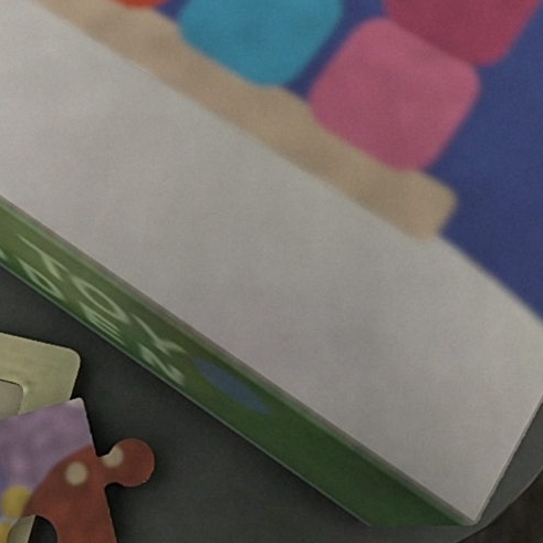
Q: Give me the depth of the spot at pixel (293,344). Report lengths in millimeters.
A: Around 98 millimeters.
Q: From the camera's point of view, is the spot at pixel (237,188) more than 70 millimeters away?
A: Yes.
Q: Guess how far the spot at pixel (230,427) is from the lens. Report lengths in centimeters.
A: Its depth is about 14.7 centimeters.
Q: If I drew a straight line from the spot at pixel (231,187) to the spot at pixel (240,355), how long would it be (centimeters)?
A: My estimate is 2.5 centimeters.
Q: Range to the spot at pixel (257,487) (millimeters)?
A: 146 millimeters, roughly.
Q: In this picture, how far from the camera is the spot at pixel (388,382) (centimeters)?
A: Its depth is about 9.8 centimeters.
